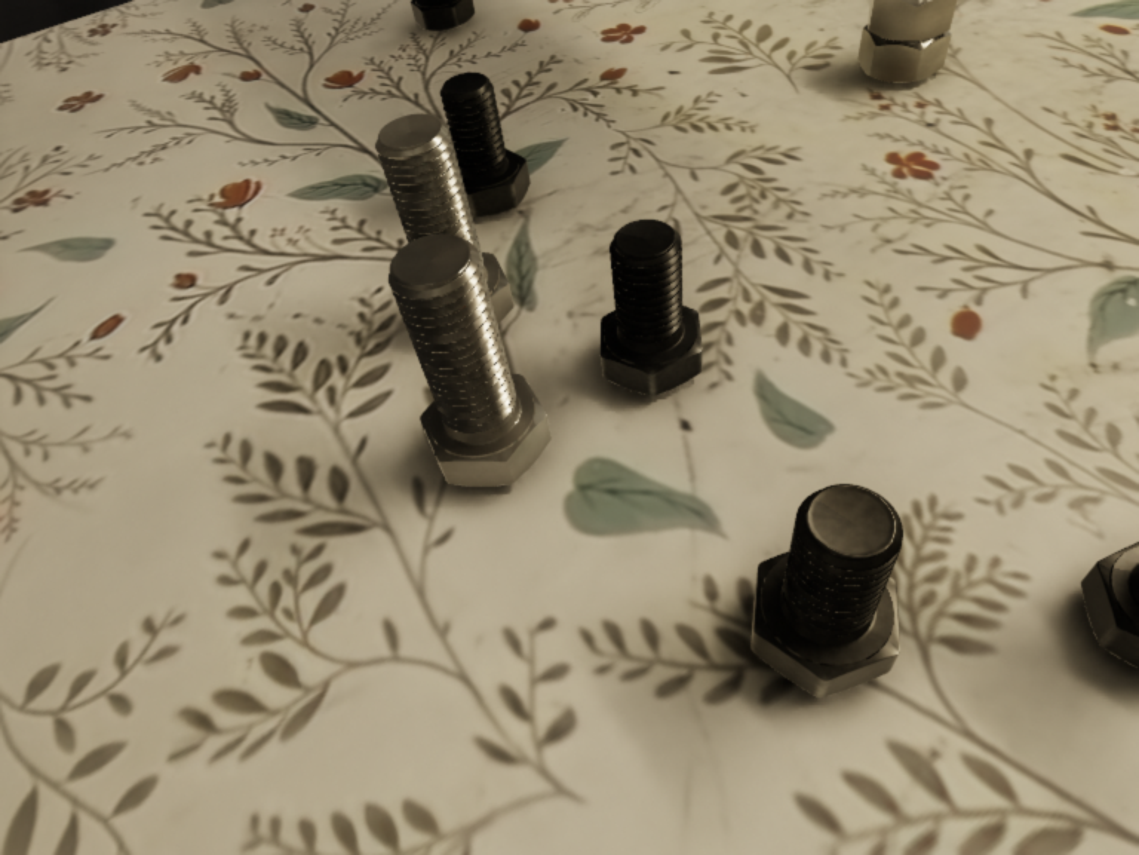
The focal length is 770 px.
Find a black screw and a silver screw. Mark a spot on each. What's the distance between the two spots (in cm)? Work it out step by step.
Black screw: pixel (657, 351), depth ≈ 16.2 cm
Silver screw: pixel (476, 388), depth ≈ 14.1 cm
Offset across the image ≈ 3.7 cm
Depth offset = 16.2 - 14.1 = 2.1 cm
Straight-line distance = √(offset across the image² + depth offset²) = √(3.7² + 2.1²) = 4.3 cm
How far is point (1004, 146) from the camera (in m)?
0.213
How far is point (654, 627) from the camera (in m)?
0.134
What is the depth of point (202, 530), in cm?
15.9
